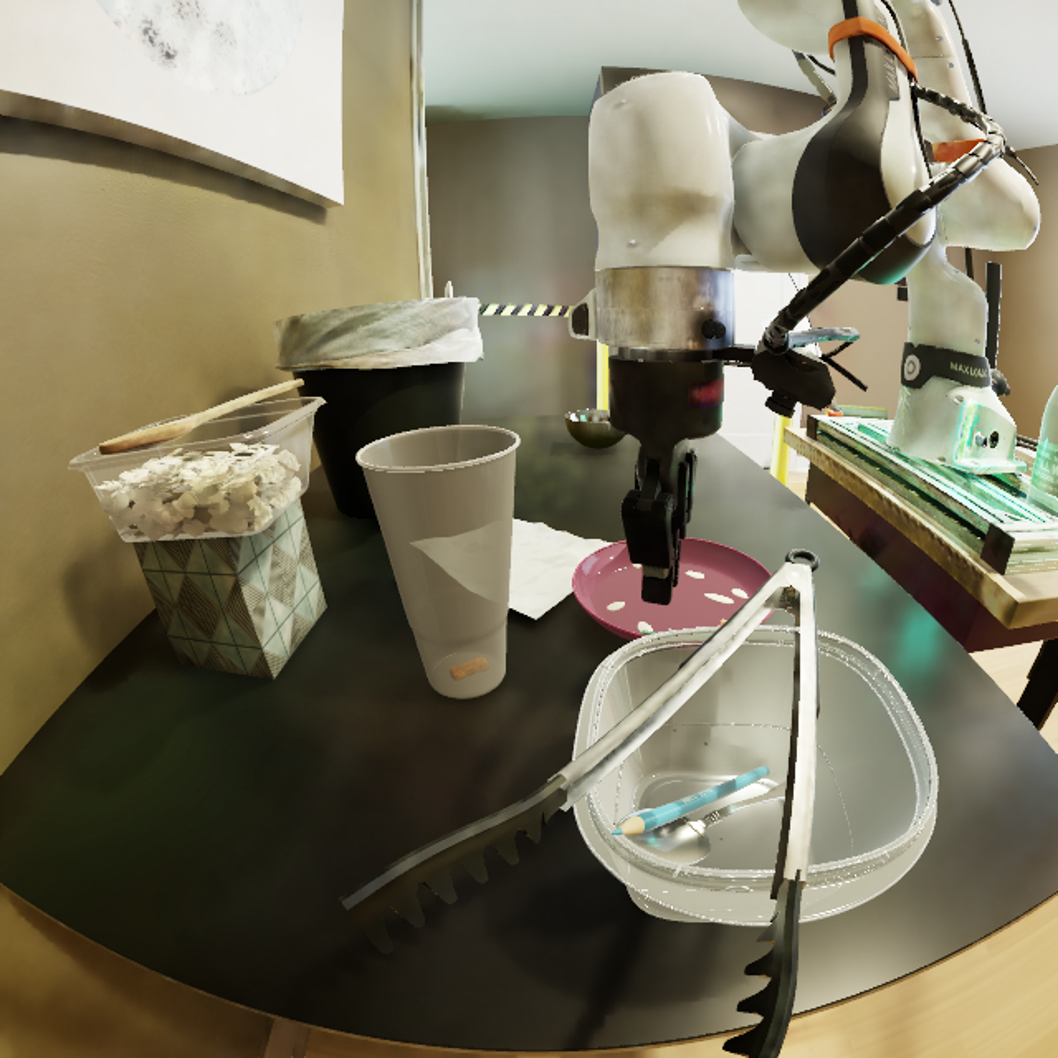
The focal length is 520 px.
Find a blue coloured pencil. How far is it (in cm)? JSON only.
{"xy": [708, 795], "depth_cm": 19.6}
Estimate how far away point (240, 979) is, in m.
0.152
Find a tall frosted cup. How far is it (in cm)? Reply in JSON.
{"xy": [452, 546], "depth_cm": 28.5}
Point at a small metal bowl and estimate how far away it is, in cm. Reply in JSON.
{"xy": [586, 430], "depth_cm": 88.4}
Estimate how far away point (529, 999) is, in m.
0.160
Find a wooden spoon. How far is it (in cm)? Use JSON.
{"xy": [144, 438], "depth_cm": 23.6}
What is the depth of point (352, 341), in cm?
52.7
